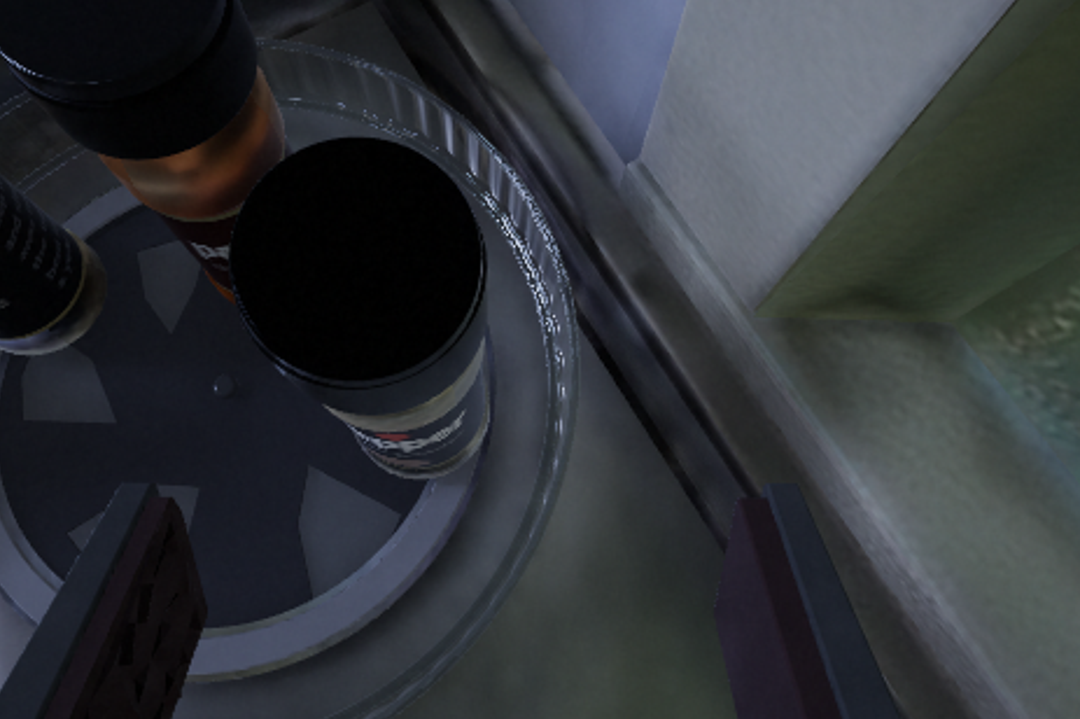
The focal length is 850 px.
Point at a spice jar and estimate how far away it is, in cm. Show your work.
Pixel: (360, 215)
Edges: (228, 262), (482, 262)
Size in the image = 482 - 228 = 254 px
True size ≈ 3.9 cm
Depth = focal length · true size / size in the image = 850 · 3.9 / 254 = 13.1 cm
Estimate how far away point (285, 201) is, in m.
0.134
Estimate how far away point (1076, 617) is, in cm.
17.7
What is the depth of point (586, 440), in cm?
24.7
